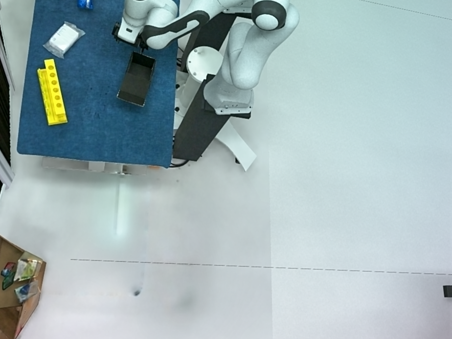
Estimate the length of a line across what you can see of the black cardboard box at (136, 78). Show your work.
Real span ≈ 10.8 cm
Edges: (124, 74), (150, 83)
Span in pixels = √((150 - 124)² + (83 - 74)²) = 28 px
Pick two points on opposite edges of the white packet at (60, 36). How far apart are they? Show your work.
Real span ≈ 8.0 cm
Edges: (55, 32), (71, 45)
Span in pixels = √((71 - 55)² + (45 - 32)²) = 21 px
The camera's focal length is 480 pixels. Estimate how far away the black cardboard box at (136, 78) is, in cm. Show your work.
Depth = focal length · real span / span in pixels = 480 · 10.8 / 28 = 185.1 cm
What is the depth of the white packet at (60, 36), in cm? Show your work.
Depth = focal length · real span / span in pixels = 480 · 8.0 / 21 = 182.9 cm
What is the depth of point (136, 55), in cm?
198.8
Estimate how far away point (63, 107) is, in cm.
183.5
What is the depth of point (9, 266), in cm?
223.2
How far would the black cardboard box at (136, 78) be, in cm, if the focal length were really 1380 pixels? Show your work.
Depth = focal length · real span / span in pixels = 1380 · 10.8 / 28 = 532.3 cm
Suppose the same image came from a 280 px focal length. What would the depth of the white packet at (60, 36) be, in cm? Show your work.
Depth = focal length · real span / span in pixels = 280 · 8.0 / 21 = 106.7 cm
